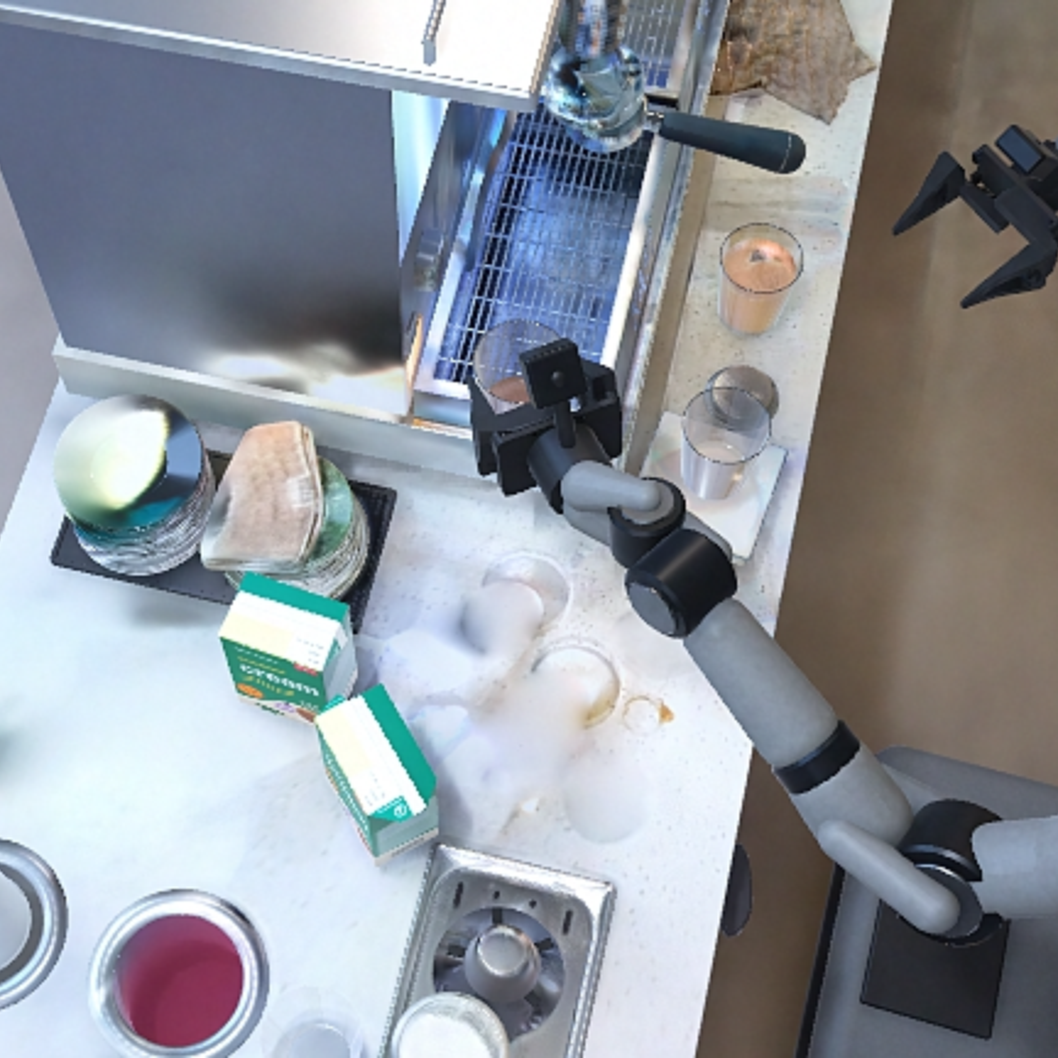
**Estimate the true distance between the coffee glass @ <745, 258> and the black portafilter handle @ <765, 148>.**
0.22 m

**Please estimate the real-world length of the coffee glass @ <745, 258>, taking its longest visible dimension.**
0.11 m

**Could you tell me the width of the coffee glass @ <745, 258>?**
0.08 m

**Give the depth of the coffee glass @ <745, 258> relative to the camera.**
1.80 m

